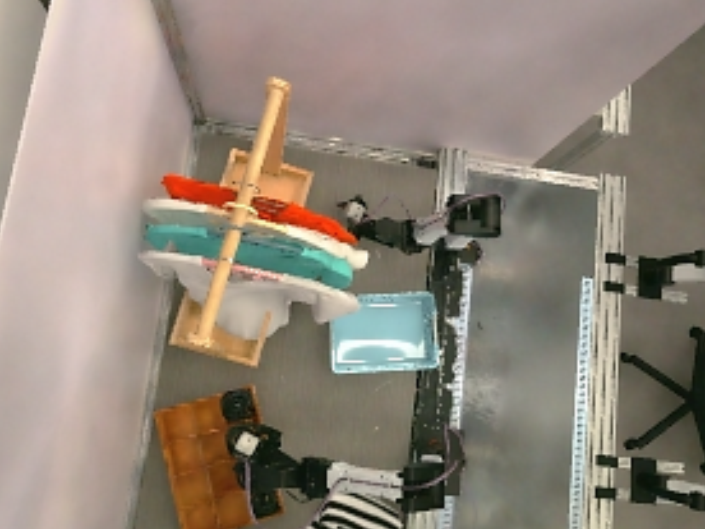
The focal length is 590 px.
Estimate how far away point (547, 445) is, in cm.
171.9
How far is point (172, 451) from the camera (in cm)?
157.2
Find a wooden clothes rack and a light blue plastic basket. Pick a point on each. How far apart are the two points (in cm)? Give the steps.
Wooden clothes rack: at (274, 172), depth ≈ 167.4 cm
Light blue plastic basket: at (381, 336), depth ≈ 169.2 cm
Gap across the image ≈ 55.7 cm
Depth gap = 169.2 - 167.4 = 1.8 cm
Distance = √(gap across the image² + depth gap²) = √(55.7² + 1.8²) = 55.7 cm
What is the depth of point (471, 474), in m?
1.678
